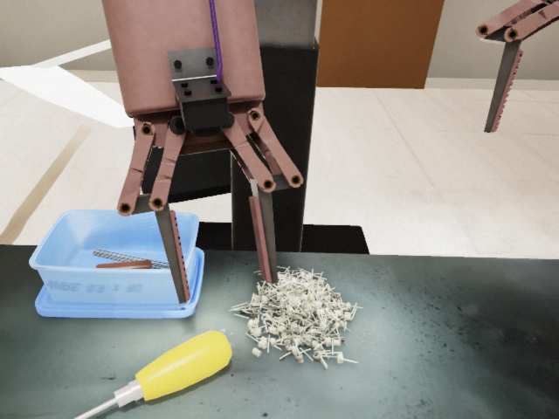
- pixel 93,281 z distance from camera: 12 inches
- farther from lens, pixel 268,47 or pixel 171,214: pixel 268,47
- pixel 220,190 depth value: 48 inches
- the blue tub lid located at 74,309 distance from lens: 13 inches
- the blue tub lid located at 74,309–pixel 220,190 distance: 36 inches
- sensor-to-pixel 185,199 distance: 47 inches
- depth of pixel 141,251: 15 inches
